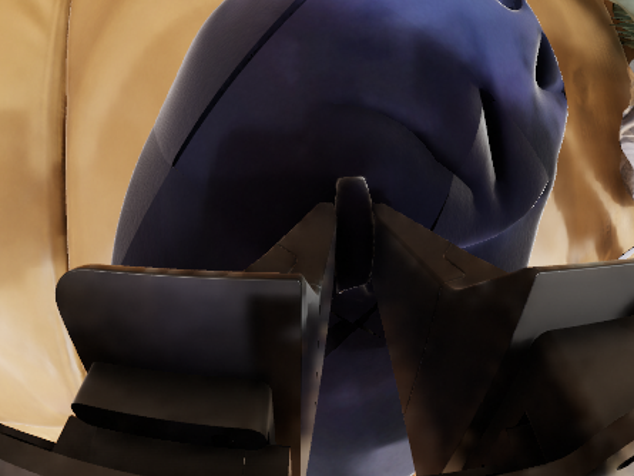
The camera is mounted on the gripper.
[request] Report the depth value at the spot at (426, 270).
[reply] 6.7 centimeters
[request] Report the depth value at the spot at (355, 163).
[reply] 11.4 centimeters
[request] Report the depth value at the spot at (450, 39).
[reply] 14.0 centimeters
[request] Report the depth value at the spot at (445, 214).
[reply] 12.4 centimeters
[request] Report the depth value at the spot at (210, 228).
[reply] 13.3 centimeters
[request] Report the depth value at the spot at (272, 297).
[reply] 3.8 centimeters
